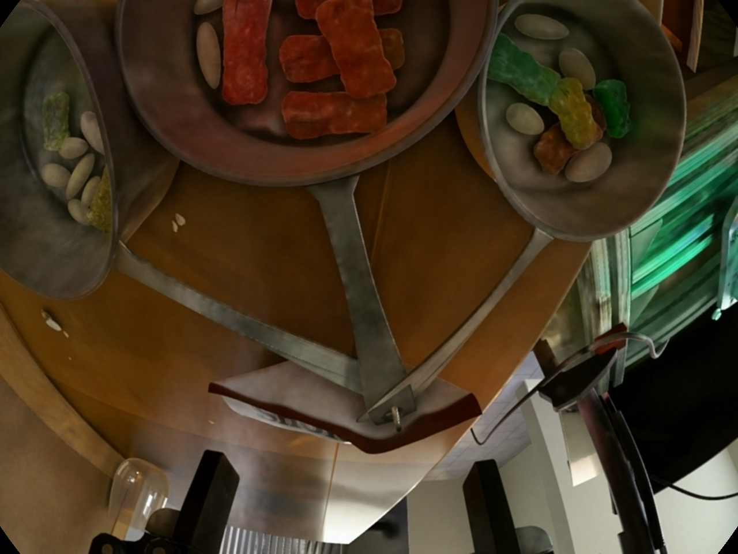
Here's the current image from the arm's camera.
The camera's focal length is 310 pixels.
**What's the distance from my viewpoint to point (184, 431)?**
19.2 cm

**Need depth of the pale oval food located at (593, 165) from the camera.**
6.9 cm

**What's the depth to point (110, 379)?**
15.7 cm

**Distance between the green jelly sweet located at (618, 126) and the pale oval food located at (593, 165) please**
1.5 cm

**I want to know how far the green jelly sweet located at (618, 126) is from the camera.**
6.0 cm

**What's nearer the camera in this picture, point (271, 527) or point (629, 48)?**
point (629, 48)

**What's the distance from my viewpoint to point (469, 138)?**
6.6 cm

